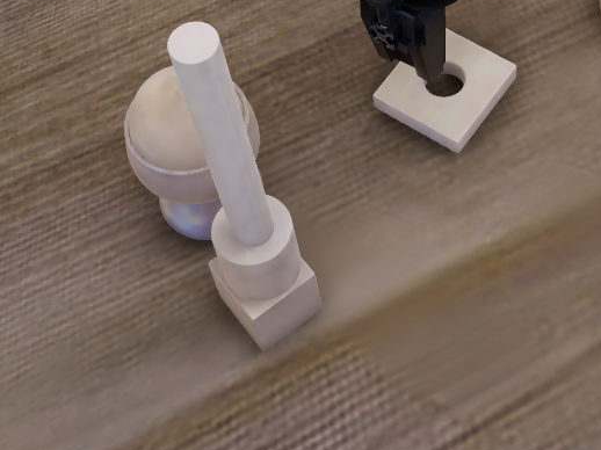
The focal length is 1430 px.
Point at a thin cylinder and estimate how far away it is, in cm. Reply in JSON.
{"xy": [250, 203], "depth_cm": 47.3}
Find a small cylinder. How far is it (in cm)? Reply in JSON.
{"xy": [282, 266], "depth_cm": 50.5}
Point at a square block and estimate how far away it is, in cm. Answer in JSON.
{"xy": [476, 67], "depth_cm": 59.8}
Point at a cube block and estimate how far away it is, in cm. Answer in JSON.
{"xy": [272, 313], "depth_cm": 52.2}
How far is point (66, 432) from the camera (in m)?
0.524
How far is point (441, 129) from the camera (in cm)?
58.2
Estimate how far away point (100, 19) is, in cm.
63.0
